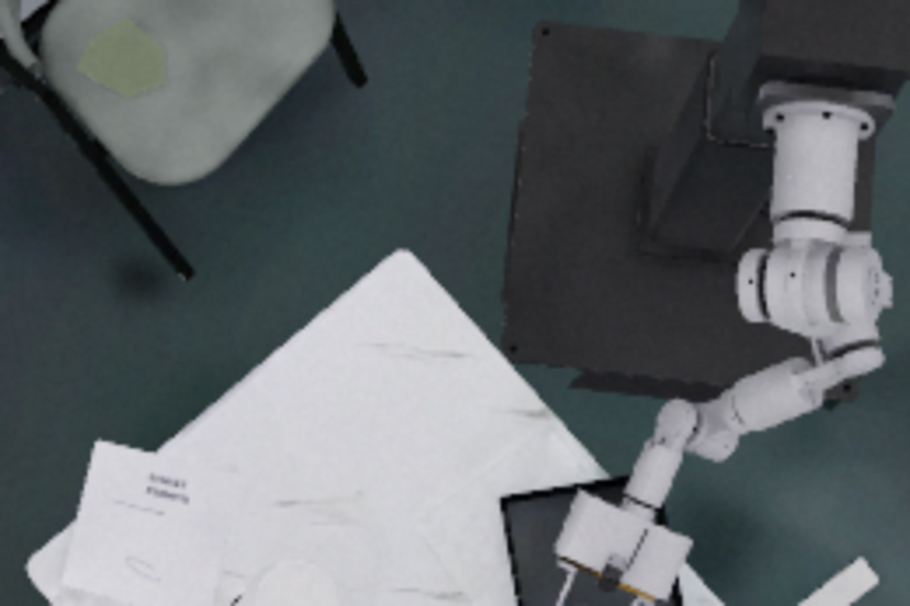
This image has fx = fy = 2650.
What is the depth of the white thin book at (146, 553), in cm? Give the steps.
True size: about 20.7 cm
Endpoints: (133, 605), (170, 459)
Size in pixels = sqrt((170 - 133)^2 + (605 - 459)^2) = 151 px
Distance = focal length * true size / size in pixels = 2650 * 20.7 / 151 = 363.3 cm
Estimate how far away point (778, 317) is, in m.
3.062
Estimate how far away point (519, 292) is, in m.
4.221
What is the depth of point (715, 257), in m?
4.230
